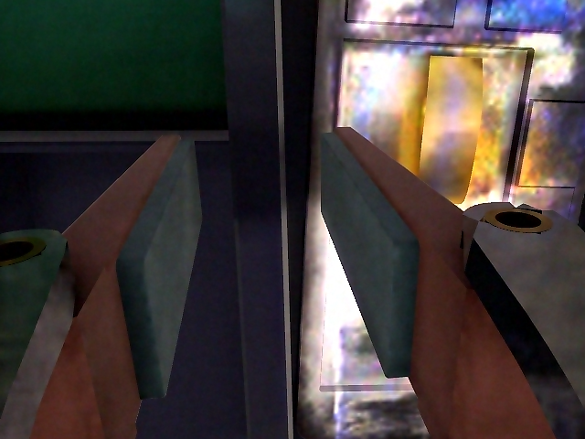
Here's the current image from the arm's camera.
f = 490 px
What's the camera's distance to point x=435, y=37 (centimetres)?
Answer:
11.7
What's the camera's distance to point x=167, y=424 (centimetres)?
Answer:
18.0
What's the camera's distance to point x=325, y=269 (centimetres)?
Answer:
13.2
What's the camera's distance to point x=376, y=330 (centimetres)?
Answer:
6.7
What's the camera's distance to point x=447, y=19 (centimetres)?
Answer:
11.5
